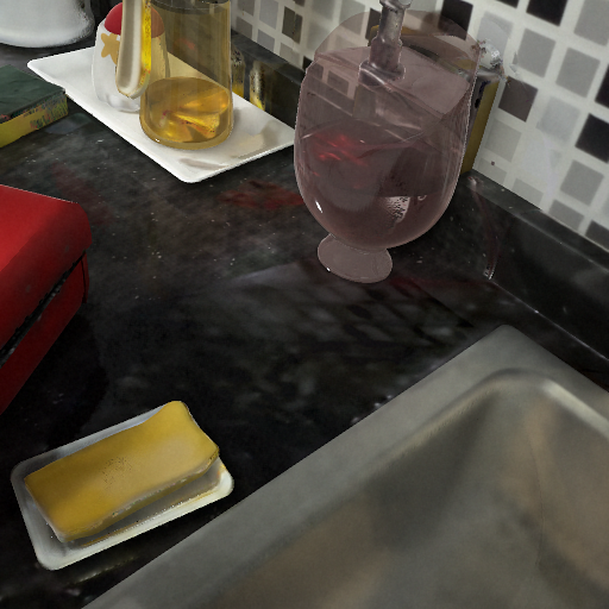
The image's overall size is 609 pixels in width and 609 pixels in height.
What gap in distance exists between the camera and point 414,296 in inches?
19.90

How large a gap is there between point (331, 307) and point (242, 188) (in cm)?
15.2

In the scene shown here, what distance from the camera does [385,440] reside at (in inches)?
15.97

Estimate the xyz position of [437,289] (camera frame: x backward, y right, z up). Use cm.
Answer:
(-51.4, 9.5, 1.1)

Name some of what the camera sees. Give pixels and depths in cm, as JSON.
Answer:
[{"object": "white rectangular tray", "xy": [183, 164], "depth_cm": 59.3}, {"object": "white dish", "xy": [43, 534], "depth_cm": 33.9}, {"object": "pink soap dispenser", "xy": [359, 193], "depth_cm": 46.1}, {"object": "yellow sponge", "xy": [129, 470], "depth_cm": 36.0}]

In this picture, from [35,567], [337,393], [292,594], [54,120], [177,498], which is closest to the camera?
[35,567]

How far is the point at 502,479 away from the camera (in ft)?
1.627

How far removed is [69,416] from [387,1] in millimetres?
306

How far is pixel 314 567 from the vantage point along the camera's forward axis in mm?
397

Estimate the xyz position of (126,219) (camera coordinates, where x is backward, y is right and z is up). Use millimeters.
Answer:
(-536, -133, 64)

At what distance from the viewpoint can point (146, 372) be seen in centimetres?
42.6

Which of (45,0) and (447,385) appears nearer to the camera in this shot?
(447,385)

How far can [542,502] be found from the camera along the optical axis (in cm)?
48.9

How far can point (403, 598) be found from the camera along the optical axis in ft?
1.532

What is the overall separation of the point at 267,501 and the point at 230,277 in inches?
7.10

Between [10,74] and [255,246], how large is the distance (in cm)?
29.5

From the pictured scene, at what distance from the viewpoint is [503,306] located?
1.668 feet

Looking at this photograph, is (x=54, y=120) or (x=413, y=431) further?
(x=54, y=120)
